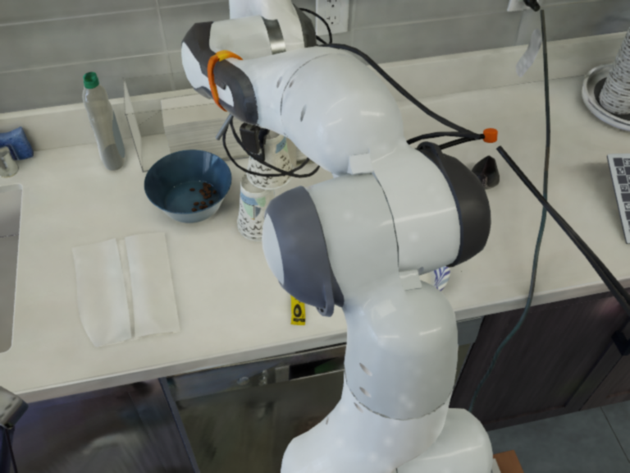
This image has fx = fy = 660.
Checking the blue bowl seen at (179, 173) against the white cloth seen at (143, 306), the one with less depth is the white cloth.
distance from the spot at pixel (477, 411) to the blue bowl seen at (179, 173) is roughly 1.0m
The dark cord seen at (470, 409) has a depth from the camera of 1.5m.
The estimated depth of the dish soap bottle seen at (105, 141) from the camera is 1.4m.
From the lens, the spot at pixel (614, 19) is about 1.6m away.
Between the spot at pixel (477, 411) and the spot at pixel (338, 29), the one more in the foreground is the spot at pixel (338, 29).
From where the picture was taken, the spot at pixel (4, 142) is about 1.4m away.
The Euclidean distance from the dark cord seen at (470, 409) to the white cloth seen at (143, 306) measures 0.8m.
